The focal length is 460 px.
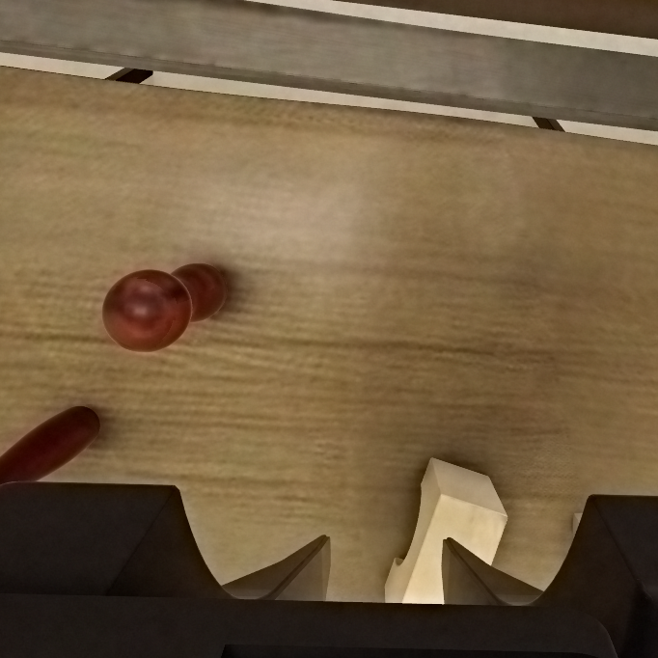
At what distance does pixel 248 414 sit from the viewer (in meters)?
0.225

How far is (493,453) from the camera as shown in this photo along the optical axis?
0.219 meters

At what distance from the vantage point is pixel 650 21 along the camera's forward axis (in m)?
0.068

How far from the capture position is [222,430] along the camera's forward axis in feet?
0.747

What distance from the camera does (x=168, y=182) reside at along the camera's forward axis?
0.667 ft

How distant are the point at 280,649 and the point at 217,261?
0.603 ft

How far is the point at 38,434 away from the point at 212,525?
8.1 cm

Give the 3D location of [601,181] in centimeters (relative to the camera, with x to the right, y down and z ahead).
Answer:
(12.7, -6.8, 18.4)

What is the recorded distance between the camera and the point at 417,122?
0.186m

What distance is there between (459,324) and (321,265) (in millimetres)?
68

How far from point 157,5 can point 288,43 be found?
0.059m

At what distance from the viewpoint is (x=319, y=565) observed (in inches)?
5.41

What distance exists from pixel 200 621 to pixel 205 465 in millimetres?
197

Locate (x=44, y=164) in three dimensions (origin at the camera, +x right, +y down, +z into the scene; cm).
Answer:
(-11.9, -7.5, 20.7)

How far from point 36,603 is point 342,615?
0.023 meters

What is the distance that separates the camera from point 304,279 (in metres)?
0.208

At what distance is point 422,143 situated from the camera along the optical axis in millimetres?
188

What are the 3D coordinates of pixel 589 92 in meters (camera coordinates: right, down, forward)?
(0.121, -0.109, 0.175)
